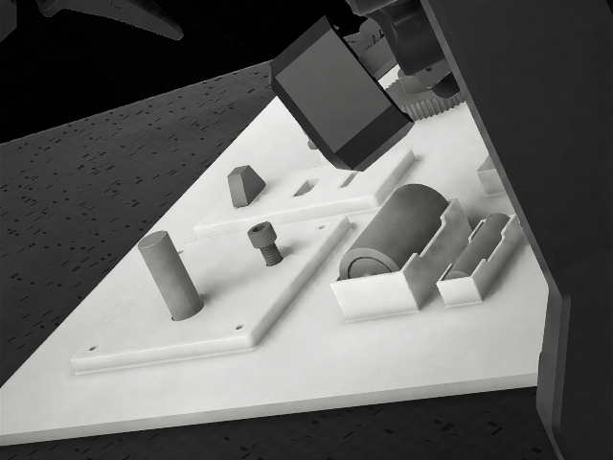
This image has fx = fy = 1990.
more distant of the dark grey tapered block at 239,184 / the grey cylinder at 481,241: the dark grey tapered block
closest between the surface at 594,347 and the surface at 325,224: the surface at 594,347
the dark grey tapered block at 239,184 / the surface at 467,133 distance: 12.4 cm
